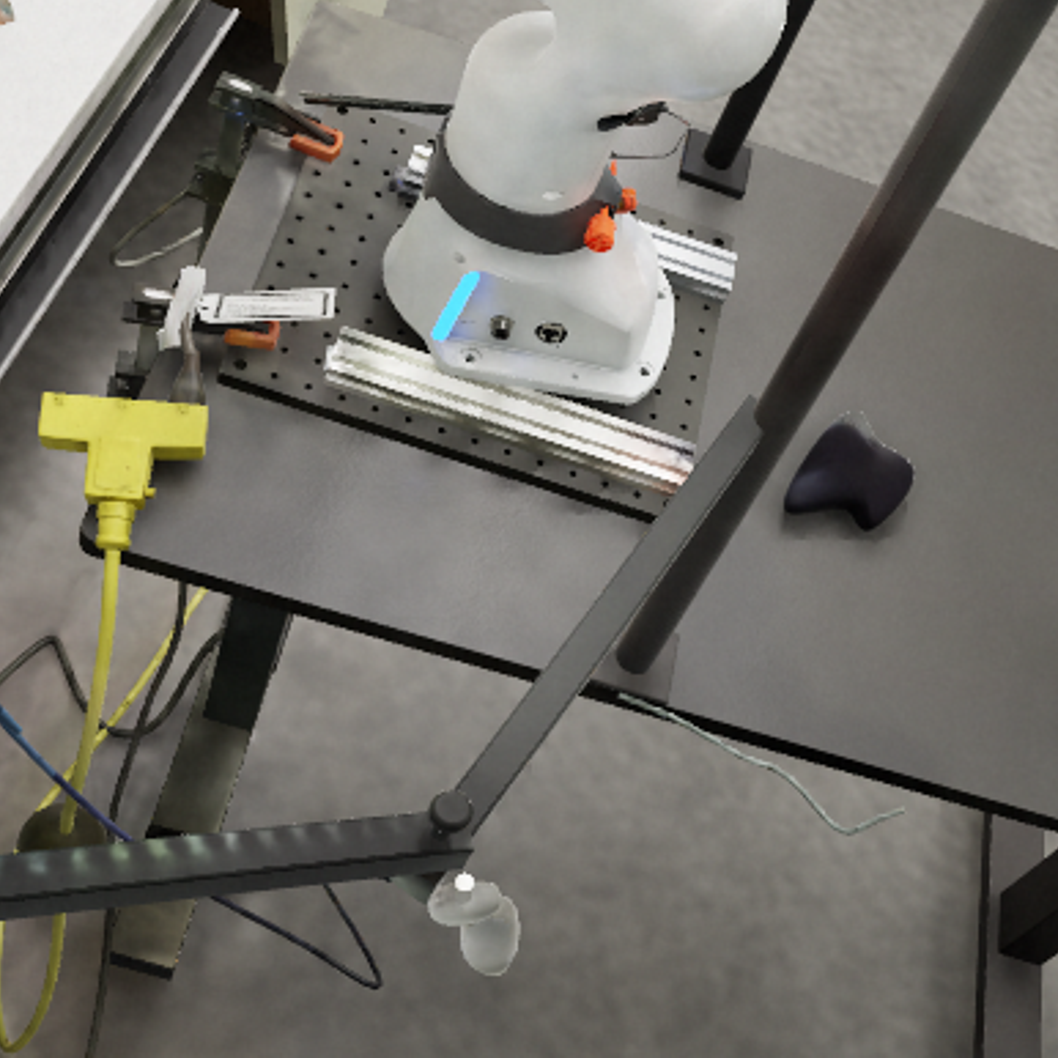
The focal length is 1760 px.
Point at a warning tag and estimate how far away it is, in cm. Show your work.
Location: (267, 308)
Edge pixels: (197, 310), (334, 302)
Span in pixels = √((334 - 197)² + (310 - 302)²) = 137 px
True span ≈ 9.3 cm
Distance = focal length · true span / span in pixels = 1760 · 9.3 / 137 = 119.5 cm
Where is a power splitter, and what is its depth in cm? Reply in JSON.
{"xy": [111, 478], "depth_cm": 114.3}
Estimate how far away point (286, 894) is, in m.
1.882
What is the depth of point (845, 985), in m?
2.015
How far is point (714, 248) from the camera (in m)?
1.422
